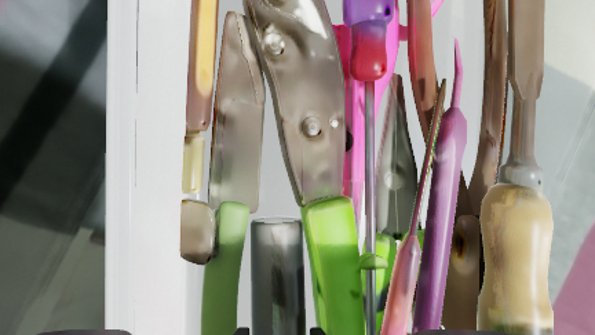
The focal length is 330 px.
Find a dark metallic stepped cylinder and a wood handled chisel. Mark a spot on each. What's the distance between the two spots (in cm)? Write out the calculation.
Dark metallic stepped cylinder: at (267, 321), depth ≈ 12.1 cm
Wood handled chisel: at (522, 196), depth ≈ 11.7 cm
Difference across the image ≈ 10.1 cm
Depth difference = 12.1 - 11.7 = 0.4 cm
Straight-line distance = √(difference across the image² + depth difference²) = √(10.1² + 0.4²) = 10.1 cm
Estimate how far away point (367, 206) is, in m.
0.129
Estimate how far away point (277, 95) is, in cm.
12.1
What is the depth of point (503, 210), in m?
0.119
